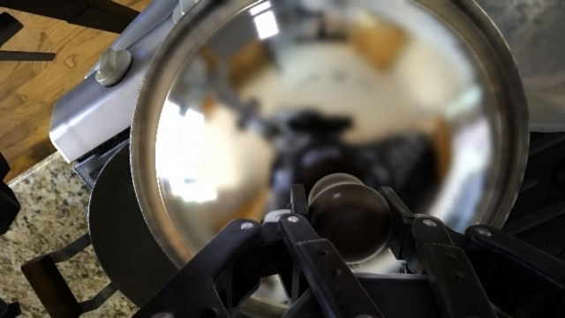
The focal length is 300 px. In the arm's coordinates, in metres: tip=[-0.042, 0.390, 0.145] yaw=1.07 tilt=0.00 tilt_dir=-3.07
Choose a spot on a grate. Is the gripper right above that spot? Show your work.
Grate: pixel (520, 223)
Going straight down, the gripper lands at: (310, 126)
Gap right in the image ≈ 0.294 m
Gap up in the image ≈ -0.126 m
Image right, in the arm's axes = (cos(yaw), sin(yaw)) = (cos(1.07), sin(1.07)) = (0.480, 0.877)
Image up, in the arm's axes = (-sin(yaw), cos(yaw)) = (-0.877, 0.480)
Move = gap right × image right + gap up × image up = 0.294 × (0.480, 0.877) + (-0.126) × (-0.877, 0.480) = (0.252, 0.197) m
New position = tip + move = (-0.042, 0.390) + (0.252, 0.197) = (0.210, 0.587) m
Distance to move = √(0.252² + 0.197²) = 0.320 m
Lined up (within 0.02 m)? 0.320 ≥ 0.02, so no
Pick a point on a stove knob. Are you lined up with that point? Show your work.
Stove knob: pixel (118, 64)
Going straight down, the gripper lands at: (310, 126)
Gap right in the image ≈ -0.233 m
Gap up in the image ≈ 0.066 m
Image right, in the arm's axes = (cos(yaw), sin(yaw)) = (cos(1.07), sin(1.07)) = (0.480, 0.877)
Image up, in the arm's axes = (-sin(yaw), cos(yaw)) = (-0.877, 0.480)
Move = gap right × image right + gap up × image up = -0.233 × (0.480, 0.877) + 0.066 × (-0.877, 0.480) = (-0.170, -0.173) m
New position = tip + move = (-0.042, 0.390) + (-0.170, -0.173) = (-0.212, 0.217) m
Distance to move = √((-0.170)² + (-0.173)²) = 0.243 m
Lined up (within 0.02 m)? 0.243 ≥ 0.02, so no
